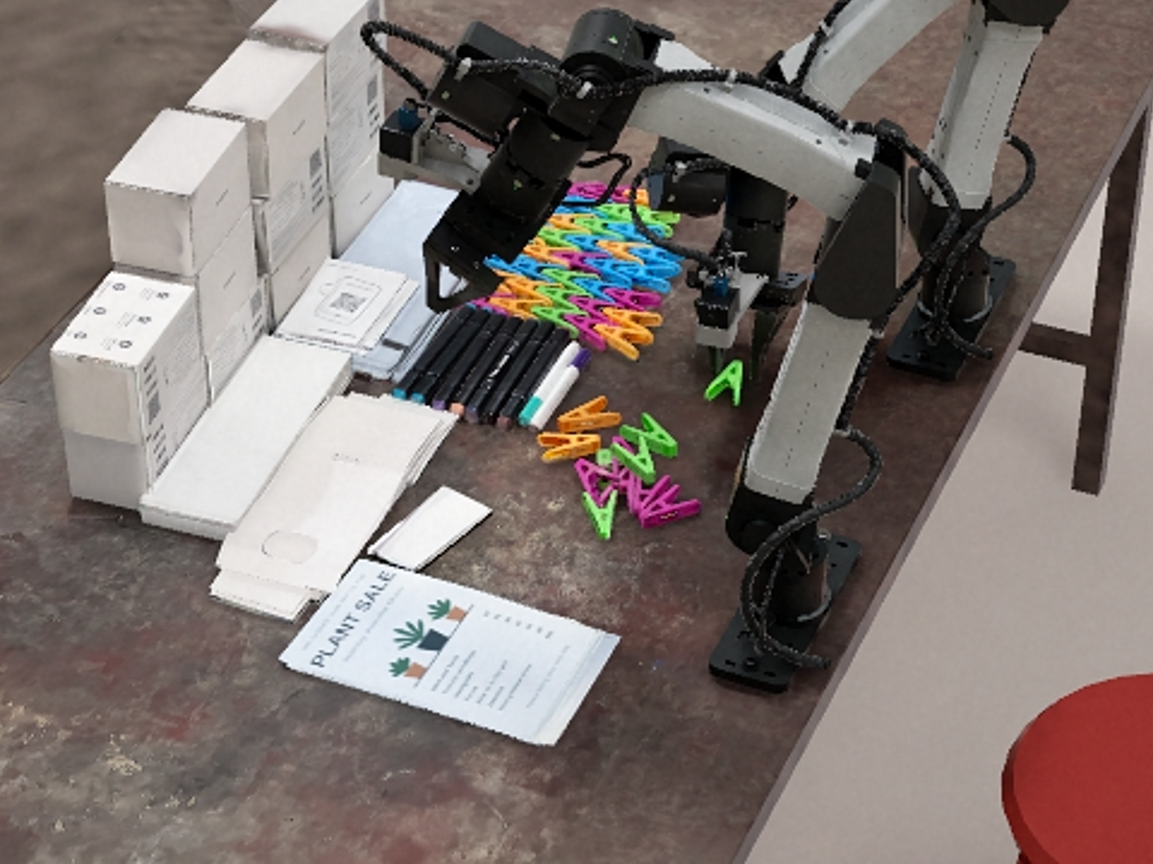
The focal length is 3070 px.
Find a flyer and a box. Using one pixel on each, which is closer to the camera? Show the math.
Flyer: pixel (529, 651), depth ≈ 254.0 cm
Box: pixel (279, 291), depth ≈ 287.5 cm
Comparison: 254.0 < 287.5
Closer to the camera: flyer
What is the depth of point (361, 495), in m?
2.697
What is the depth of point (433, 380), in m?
2.829
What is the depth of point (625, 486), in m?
2.708
